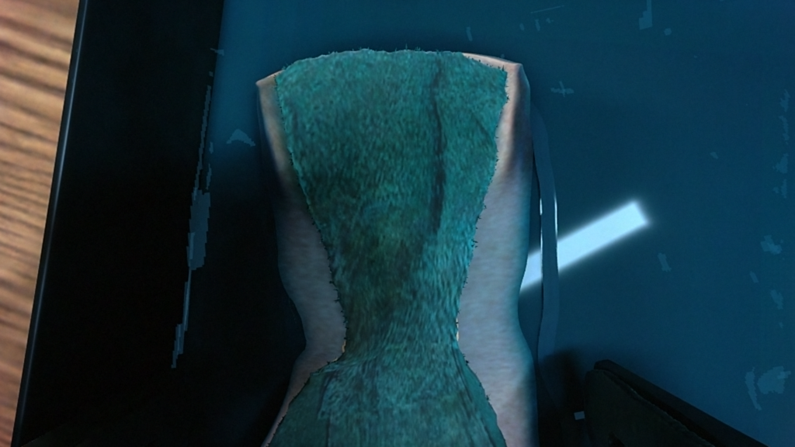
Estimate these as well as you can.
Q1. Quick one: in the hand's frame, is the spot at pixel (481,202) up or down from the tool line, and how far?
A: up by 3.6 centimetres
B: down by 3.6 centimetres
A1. A: up by 3.6 centimetres

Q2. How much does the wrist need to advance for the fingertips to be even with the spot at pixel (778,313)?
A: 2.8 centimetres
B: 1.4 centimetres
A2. B: 1.4 centimetres

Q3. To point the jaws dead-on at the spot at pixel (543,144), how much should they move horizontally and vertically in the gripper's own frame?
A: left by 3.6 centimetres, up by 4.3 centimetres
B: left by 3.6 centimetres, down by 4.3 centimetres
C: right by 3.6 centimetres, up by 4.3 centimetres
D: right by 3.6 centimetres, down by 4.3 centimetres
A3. C: right by 3.6 centimetres, up by 4.3 centimetres

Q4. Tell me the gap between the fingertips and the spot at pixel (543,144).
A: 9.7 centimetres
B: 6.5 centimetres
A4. B: 6.5 centimetres

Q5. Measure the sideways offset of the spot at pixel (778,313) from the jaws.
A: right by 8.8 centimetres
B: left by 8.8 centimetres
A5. A: right by 8.8 centimetres

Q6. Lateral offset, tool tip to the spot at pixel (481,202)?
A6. right by 1.9 centimetres

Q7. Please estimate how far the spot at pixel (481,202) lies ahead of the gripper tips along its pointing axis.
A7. 1.4 centimetres

